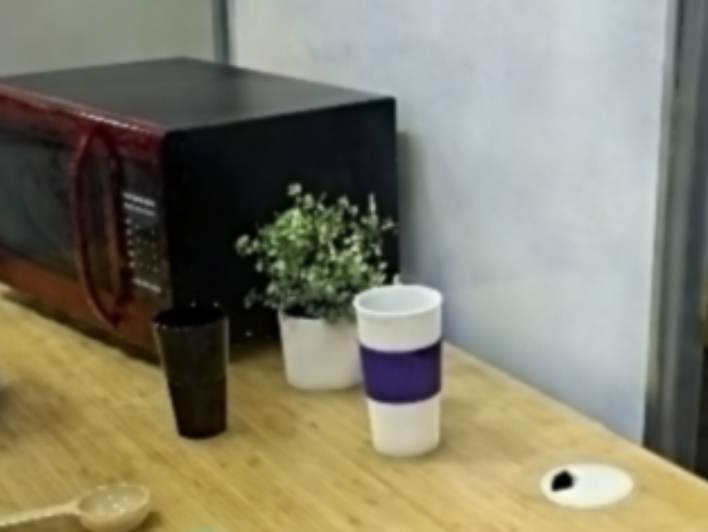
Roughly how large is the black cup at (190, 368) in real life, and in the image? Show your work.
Actual size ~ 14.3 cm
Edges: (190, 303), (190, 439)
Size in the image = 439 - 303 = 136 px
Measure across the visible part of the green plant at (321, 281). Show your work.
Actual size ~ 20.7 cm
Edges: (308, 213), (343, 388)
Size in the image = sqrt((343 - 308)**2 + (388 - 213)**2) = 178 px
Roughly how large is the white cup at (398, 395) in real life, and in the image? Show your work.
Actual size ~ 17.6 cm
Edges: (398, 285), (398, 457)
Size in the image = 457 - 285 = 172 px
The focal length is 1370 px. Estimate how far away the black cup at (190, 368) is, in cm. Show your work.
Distance = focal length * actual size / size in the image = 1370 * 14.3 / 136 = 144.1 cm
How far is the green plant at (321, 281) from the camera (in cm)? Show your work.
Distance = focal length * actual size / size in the image = 1370 * 20.7 / 178 = 159.3 cm
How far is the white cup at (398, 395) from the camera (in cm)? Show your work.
Distance = focal length * actual size / size in the image = 1370 * 17.6 / 172 = 140.2 cm
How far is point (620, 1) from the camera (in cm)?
141.8
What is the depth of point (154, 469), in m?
1.385
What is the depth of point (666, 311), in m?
1.433
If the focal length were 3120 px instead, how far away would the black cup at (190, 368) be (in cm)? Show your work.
Distance = focal length * actual size / size in the image = 3120 * 14.3 / 136 = 328.1 cm
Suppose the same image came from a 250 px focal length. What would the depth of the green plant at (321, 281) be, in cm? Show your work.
Distance = focal length * actual size / size in the image = 250 * 20.7 / 178 = 29.1 cm
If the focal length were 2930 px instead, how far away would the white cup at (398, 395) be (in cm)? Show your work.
Distance = focal length * actual size / size in the image = 2930 * 17.6 / 172 = 299.8 cm
